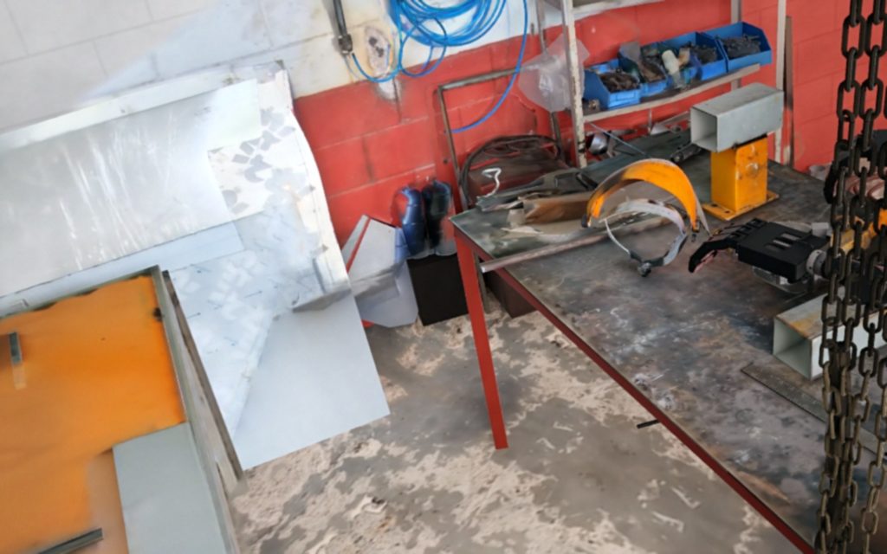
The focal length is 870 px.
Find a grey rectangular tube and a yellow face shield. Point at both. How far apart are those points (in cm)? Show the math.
Grey rectangular tube: at (748, 121), depth ≈ 212.0 cm
Yellow face shield: at (666, 186), depth ≈ 200.9 cm
Offset in the image plane ≈ 28.5 cm
Depth offset = 212.0 - 200.9 = 11.1 cm
Straight-line distance = √(offset in the image plane² + depth offset²) = √(28.5² + 11.1²) = 30.6 cm
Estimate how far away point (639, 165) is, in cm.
206.7
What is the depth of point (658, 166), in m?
2.04
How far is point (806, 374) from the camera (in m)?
1.69
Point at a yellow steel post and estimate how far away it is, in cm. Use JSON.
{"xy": [739, 164], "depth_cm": 215.7}
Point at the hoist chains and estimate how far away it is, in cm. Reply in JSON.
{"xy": [838, 464], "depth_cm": 98.4}
